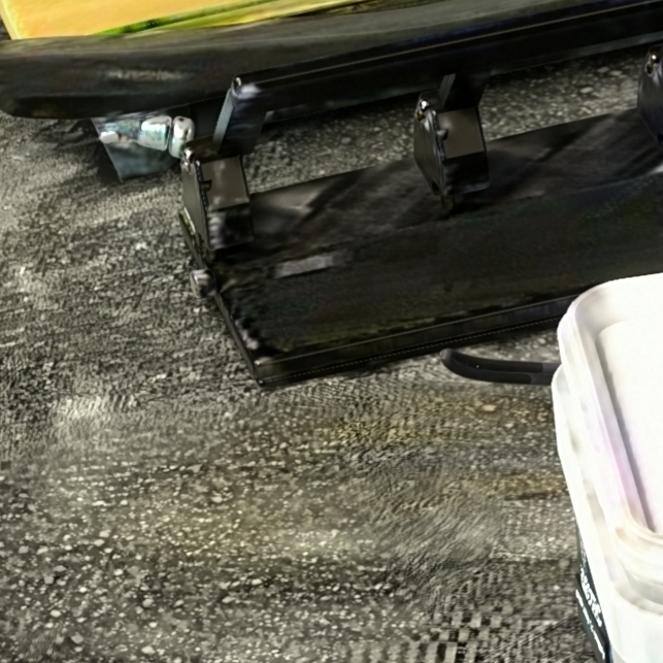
<question>What's the distance from my viewpoint to pixel <610, 231>?</question>
<answer>2.42 m from the camera.</answer>
<question>So how far is pixel <125, 128> from pixel <625, 602>?</question>
<answer>Just about 0.75 m.</answer>
<question>I'd like to know which is nearer the camera: pixel <208, 187> or pixel <625, 602>.</question>
<answer>The nearer one is pixel <625, 602>.</answer>
<question>How far is pixel <610, 231> from pixel <189, 454>?</question>
<answer>I get 0.24 m.</answer>
<question>Is the gap between the camera and pixel <125, 128> smaller than 2 m? Yes or no?</question>
<answer>No.</answer>
<question>Please report the distance between the lens and pixel <340, 177>.</question>
<answer>Pixel <340, 177> sits about 2.48 m away.</answer>
